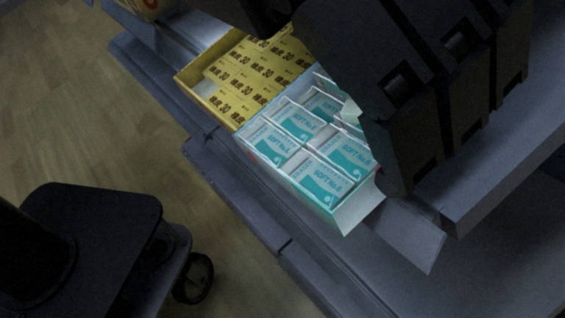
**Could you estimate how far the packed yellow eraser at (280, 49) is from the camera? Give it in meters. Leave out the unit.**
0.415

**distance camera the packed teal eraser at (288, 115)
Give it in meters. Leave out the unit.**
0.339

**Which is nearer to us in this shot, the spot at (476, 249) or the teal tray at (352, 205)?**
teal tray at (352, 205)

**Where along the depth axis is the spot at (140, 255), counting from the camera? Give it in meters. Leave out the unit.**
1.051

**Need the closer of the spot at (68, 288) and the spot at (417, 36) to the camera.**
spot at (417, 36)

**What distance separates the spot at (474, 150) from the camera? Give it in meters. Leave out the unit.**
0.292

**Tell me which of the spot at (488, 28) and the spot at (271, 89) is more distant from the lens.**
spot at (271, 89)

